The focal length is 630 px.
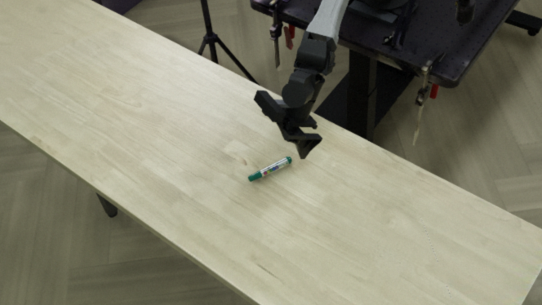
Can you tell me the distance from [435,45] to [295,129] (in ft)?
1.72

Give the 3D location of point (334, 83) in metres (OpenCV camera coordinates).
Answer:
(0.269, -0.295, 2.706)

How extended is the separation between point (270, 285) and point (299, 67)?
48.4cm

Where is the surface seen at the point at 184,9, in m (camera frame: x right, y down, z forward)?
(-0.426, -0.708, 3.087)

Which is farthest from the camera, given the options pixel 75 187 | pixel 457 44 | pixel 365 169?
pixel 75 187

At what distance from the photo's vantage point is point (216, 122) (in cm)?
169.5

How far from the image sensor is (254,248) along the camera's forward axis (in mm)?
1455

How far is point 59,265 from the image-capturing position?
2.25 m

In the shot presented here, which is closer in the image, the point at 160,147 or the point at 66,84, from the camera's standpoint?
the point at 160,147

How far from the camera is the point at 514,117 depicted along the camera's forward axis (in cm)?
252.7

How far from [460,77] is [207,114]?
0.67 m

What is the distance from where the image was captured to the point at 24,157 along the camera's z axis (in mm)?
2570

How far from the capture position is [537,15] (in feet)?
9.43

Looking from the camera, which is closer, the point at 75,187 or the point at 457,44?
the point at 457,44

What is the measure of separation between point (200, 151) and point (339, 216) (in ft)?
1.32

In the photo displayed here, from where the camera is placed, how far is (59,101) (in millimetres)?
1787

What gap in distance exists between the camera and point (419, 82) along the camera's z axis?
2674mm

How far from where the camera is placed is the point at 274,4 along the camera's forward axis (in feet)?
5.96

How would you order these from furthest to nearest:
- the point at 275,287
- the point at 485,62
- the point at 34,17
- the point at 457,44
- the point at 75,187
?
the point at 485,62
the point at 75,187
the point at 34,17
the point at 457,44
the point at 275,287

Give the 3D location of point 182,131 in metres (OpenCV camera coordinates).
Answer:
(-0.237, -0.056, 1.684)

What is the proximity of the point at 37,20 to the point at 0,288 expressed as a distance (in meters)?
0.95

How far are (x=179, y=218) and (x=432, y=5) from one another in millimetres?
937
